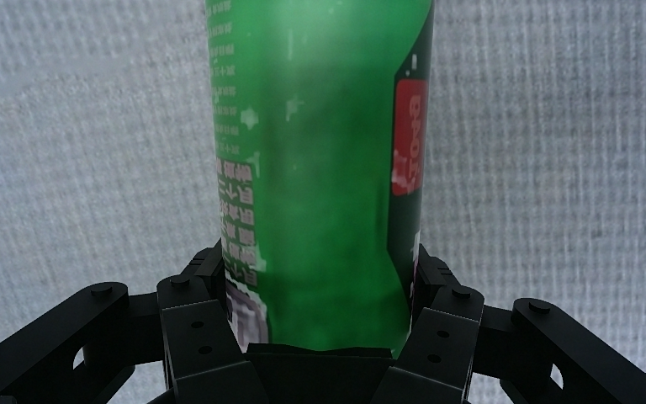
Query: Find the distance between the surface at [413, 271] and the camera. I need it in centimeters. Digits only.
Result: 12.6
Query: I need the actual distance from the surface at [34, 392] to the surface at [555, 245], not the on-screen one. I need it in centimeters. Digits only.
Result: 29.3
Query: The surface at [555, 245] — depth in centimeters? Digits only.
Result: 27.7
Query: please estimate depth for the surface at [289, 79]
I need it in centimeters. Digits only.
Result: 9.5
Query: the camera and the surface at [360, 114] more than 24 centimetres apart?
Result: No
